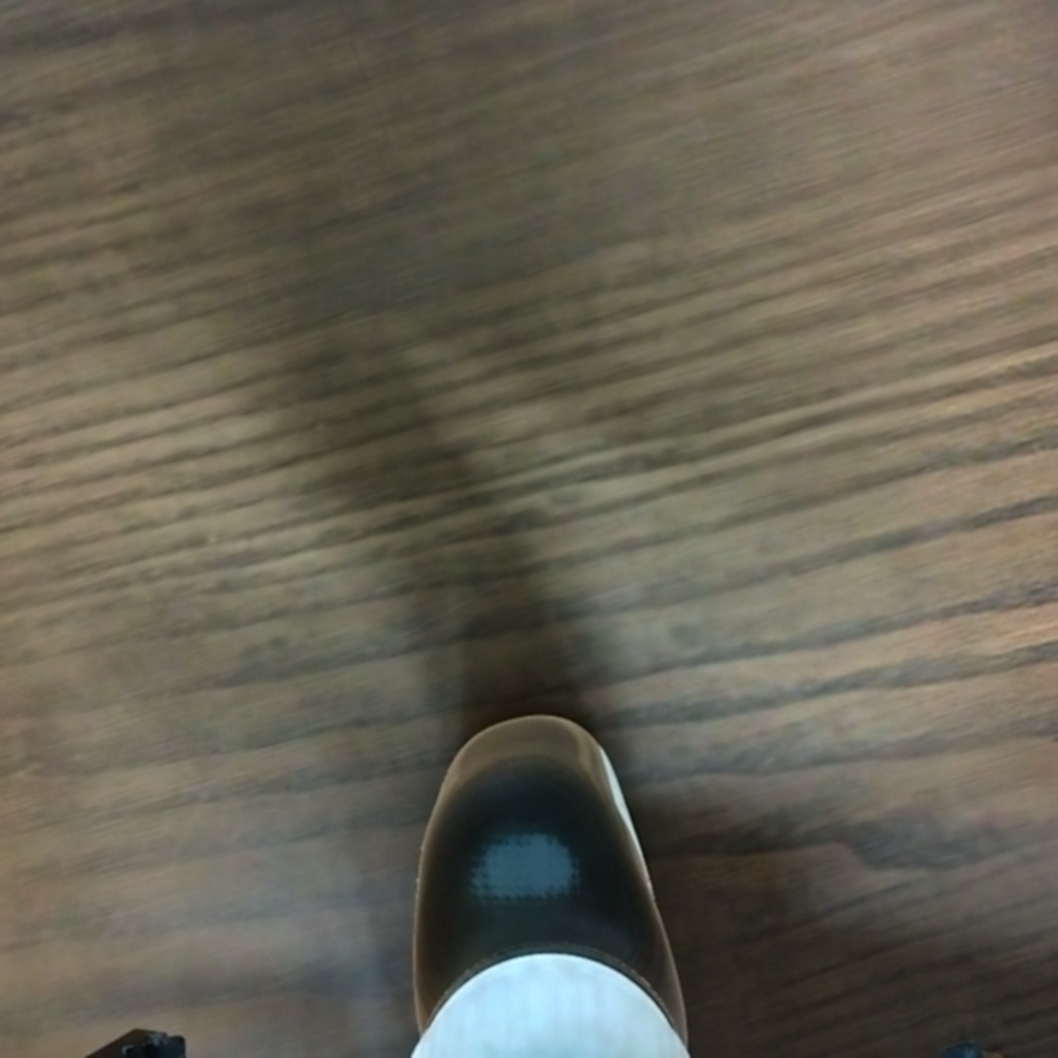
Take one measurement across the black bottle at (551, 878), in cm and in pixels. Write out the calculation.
True size ~ 3.0 cm
Endpoints: (417, 872), (650, 884)
Size in the image = sqrt((650 - 417)**2 + (884 - 872)**2) = 233 px
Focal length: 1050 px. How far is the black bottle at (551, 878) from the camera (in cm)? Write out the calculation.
Depth = focal length * true size / size in the image = 1050 * 3.0 / 233 = 13.5 cm
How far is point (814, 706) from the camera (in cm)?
20.2
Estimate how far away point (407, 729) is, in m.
0.203
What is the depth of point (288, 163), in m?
0.205
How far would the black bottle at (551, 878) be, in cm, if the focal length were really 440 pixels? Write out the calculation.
Depth = focal length * true size / size in the image = 440 * 3.0 / 233 = 5.7 cm
